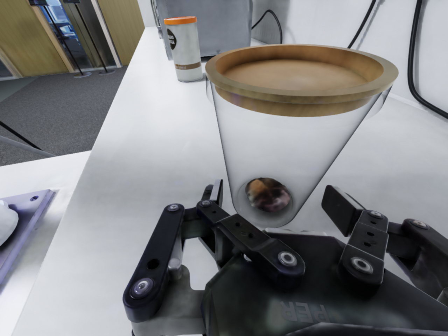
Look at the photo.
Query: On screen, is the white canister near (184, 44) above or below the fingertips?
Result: above
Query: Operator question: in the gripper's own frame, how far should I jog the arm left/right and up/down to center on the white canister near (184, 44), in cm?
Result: left: 16.3 centimeters, then up: 20.4 centimeters
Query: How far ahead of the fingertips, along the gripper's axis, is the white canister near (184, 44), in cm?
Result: 33.3 centimeters
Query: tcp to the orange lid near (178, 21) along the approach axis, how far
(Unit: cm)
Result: 31.3 centimeters
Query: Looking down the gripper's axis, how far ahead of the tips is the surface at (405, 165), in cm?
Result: 7.8 centimeters
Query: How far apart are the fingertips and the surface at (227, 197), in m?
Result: 0.055 meters
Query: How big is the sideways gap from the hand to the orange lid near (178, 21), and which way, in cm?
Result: left: 16.7 centimeters
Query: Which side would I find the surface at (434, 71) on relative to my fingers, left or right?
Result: right
